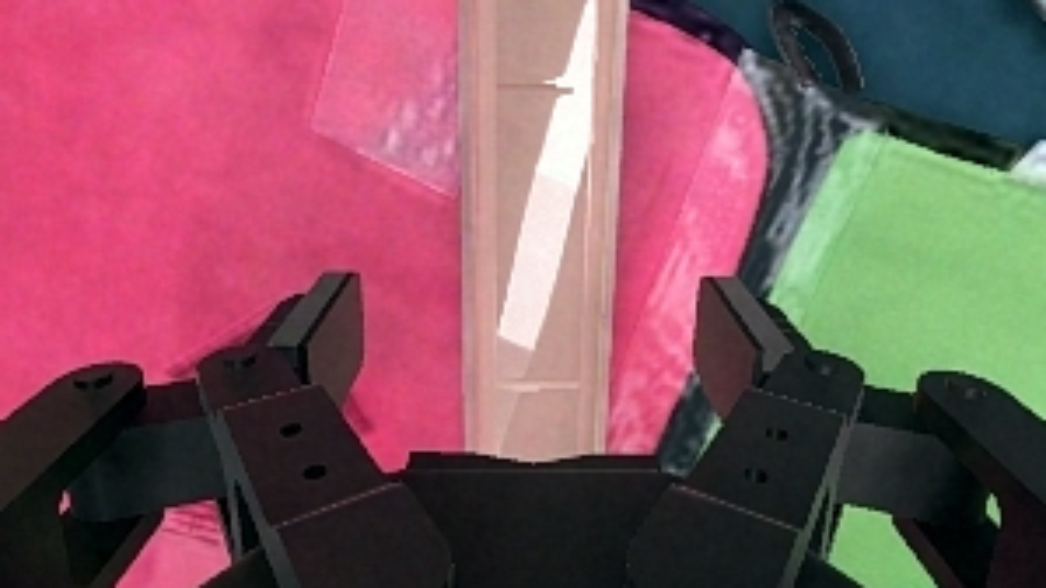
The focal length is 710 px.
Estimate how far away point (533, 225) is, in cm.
22.1
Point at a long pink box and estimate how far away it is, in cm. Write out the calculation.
Location: (557, 232)
Edge pixels: (462, 187), (619, 187)
Size in the image = 619 - 462 = 157 px
Actual size ≈ 5.2 cm
Depth = focal length × actual size / size in the image = 710 × 5.2 / 157 = 23.5 cm
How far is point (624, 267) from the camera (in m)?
0.25
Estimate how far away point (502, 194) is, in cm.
21.8
